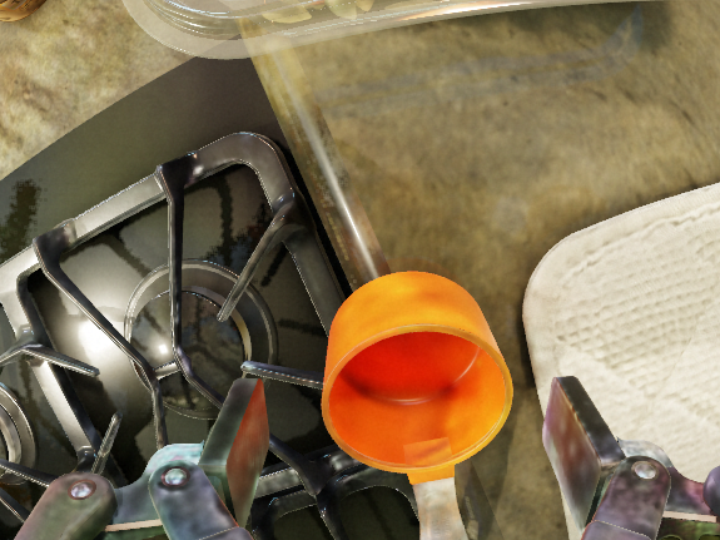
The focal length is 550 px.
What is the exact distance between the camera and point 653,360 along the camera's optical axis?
16.5cm

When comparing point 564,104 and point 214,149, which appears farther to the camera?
point 214,149

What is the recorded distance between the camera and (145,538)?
0.290ft

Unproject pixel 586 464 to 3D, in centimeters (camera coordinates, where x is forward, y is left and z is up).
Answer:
(10.5, -4.9, -4.2)

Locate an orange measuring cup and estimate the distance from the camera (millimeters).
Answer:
(413, 357), 177 millimeters

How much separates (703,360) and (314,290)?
0.716 feet

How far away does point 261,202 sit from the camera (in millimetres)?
344

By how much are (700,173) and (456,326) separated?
0.373ft

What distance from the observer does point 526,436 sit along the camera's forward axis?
0.18m

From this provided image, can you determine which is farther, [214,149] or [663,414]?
[214,149]

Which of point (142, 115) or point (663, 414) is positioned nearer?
point (663, 414)

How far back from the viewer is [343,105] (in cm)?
17.2

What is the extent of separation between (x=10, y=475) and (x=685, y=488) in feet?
1.64

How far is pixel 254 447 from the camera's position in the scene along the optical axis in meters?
0.12

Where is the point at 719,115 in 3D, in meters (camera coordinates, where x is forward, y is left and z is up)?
(0.163, -0.129, 0.058)

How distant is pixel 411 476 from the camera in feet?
0.51

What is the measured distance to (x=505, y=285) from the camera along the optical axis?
0.18 meters

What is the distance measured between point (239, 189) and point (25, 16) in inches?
9.13
